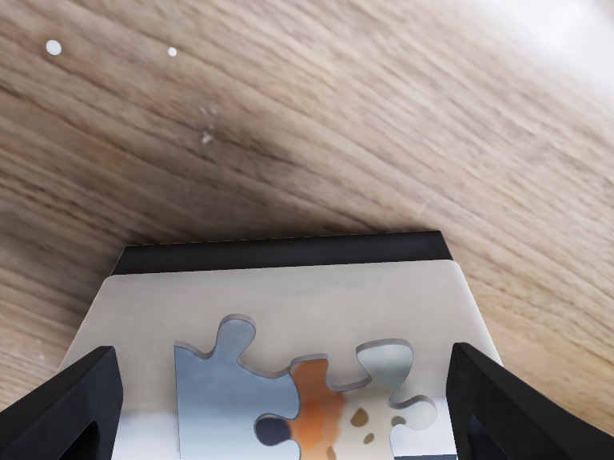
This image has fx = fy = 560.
depth from camera for the surface at (489, 103)
Measure in inches. Return JSON.
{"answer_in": 7.0}
the surface at (388, 447) further than 3 in from cam
Return JSON.
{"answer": true}
How far is the surface at (312, 391) from where the picture was taken? Measure in inches. Return JSON.
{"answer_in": 4.8}
Okay, the surface at (134, 259) versus the surface at (254, 453): which one's closer to the camera? Return JSON.
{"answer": "surface at (254, 453)"}
How far away does the surface at (408, 80) sit from the point where this was shot? Measure in inches. Return JSON.
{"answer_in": 6.8}
How long would a straight line from the surface at (489, 103) to the surface at (388, 447) be? Measure in inches. Return JSON.
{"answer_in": 4.3}
what depth is the surface at (608, 172) at
Measure in inches. Return JSON.
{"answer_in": 7.4}
